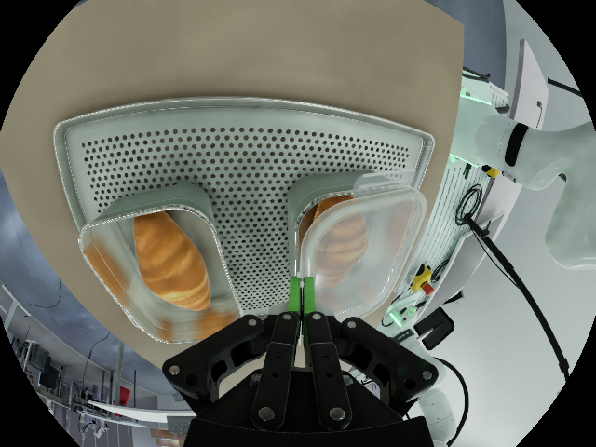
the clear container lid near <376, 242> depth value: 178 mm.
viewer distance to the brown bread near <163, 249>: 163 mm.
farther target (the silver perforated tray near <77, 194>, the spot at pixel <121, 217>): The silver perforated tray near <77, 194>.
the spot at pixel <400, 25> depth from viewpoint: 134 mm.
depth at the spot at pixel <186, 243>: 184 mm.
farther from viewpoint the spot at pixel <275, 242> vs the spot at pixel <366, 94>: The spot at pixel <275, 242>.
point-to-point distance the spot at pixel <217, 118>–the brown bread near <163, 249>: 120 mm.
